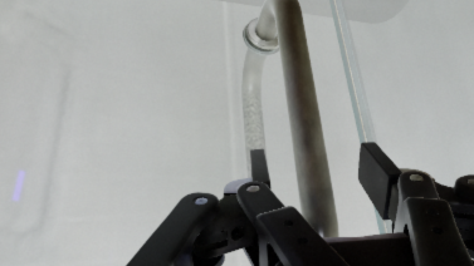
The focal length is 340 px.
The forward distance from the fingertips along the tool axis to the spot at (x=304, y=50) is 6.5 cm.
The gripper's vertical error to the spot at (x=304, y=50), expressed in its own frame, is 4.6 cm up.
